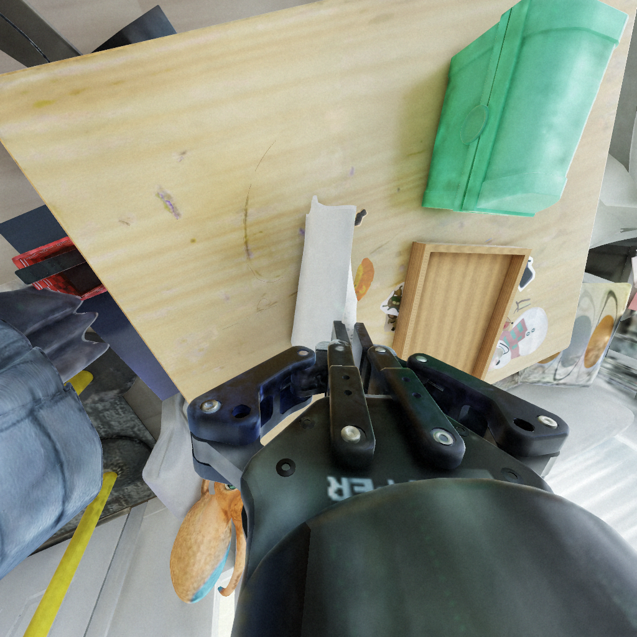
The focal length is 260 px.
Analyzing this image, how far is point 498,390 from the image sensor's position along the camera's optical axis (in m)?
0.102

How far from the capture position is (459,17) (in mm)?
232

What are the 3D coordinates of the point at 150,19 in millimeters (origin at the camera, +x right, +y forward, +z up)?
(-490, 749, 873)

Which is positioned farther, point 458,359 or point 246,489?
point 458,359

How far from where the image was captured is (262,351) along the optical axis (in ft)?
0.998

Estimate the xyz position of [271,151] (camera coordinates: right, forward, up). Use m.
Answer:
(-0.042, 0.231, 0.150)

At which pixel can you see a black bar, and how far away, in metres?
(43, 272), 0.581 metres

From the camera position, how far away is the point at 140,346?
0.782m

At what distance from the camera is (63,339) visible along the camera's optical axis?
21.65 inches

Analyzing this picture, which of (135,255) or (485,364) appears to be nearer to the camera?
(135,255)

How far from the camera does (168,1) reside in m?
0.801

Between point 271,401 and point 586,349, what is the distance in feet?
4.910

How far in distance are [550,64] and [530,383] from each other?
1.451m

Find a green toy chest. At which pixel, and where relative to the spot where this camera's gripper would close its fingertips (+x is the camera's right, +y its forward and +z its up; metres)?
(514, 159), offset (0.132, 0.027, 0.134)

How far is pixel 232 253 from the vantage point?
0.835ft

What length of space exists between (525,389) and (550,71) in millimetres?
1471

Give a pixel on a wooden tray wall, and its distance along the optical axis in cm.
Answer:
[411,289], 30.9 cm

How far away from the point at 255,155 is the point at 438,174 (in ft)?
0.602

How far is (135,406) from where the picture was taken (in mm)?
1276
